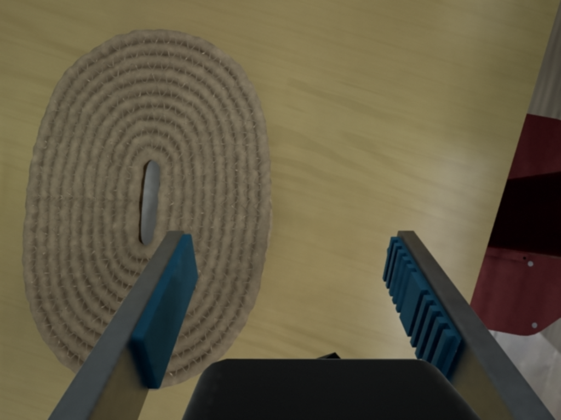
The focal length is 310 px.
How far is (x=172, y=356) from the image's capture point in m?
0.191

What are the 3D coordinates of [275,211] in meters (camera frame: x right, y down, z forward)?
(-0.004, 0.001, 0.290)

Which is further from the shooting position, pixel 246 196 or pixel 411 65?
pixel 411 65

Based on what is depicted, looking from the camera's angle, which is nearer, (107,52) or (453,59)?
(107,52)

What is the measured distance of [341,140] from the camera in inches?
11.45

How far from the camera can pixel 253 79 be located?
0.292m

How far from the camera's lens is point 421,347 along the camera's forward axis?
0.090 metres

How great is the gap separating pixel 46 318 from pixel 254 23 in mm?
291

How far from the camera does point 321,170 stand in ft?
0.953

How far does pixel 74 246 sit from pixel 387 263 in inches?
7.34

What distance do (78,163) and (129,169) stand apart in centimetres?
3.2

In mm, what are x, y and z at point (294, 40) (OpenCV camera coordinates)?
(13, -161, 293)

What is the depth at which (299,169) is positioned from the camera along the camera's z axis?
0.953 ft

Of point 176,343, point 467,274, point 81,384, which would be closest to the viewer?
point 81,384

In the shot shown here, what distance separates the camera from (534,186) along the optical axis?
529mm

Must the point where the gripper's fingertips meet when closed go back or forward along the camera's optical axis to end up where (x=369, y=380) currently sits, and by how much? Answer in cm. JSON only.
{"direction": "back", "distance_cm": 9.4}

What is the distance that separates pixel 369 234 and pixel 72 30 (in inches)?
13.43

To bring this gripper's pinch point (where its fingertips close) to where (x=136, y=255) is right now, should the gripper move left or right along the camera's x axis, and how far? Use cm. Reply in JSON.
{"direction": "left", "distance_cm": 9.4}

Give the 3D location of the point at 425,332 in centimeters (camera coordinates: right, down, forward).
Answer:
(4.1, 3.5, 8.7)

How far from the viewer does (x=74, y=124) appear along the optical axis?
0.657 feet

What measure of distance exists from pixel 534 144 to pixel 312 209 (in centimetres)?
72.9

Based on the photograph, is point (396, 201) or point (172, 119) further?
point (396, 201)

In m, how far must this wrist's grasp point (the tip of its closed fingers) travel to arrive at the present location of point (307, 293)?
0.179

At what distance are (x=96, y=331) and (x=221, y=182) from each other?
12.0 cm

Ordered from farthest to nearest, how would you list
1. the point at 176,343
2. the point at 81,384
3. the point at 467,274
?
the point at 467,274, the point at 176,343, the point at 81,384

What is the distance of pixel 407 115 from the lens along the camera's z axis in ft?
0.954

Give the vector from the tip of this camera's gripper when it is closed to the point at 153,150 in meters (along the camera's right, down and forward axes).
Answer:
(-0.086, -0.056, 0.079)
